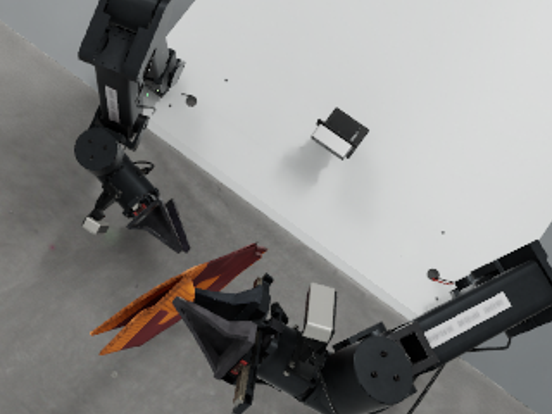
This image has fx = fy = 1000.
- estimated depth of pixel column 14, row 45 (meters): 1.64
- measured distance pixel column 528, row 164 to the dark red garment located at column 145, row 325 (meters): 0.85
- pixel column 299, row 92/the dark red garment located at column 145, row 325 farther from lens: pixel column 299, row 92
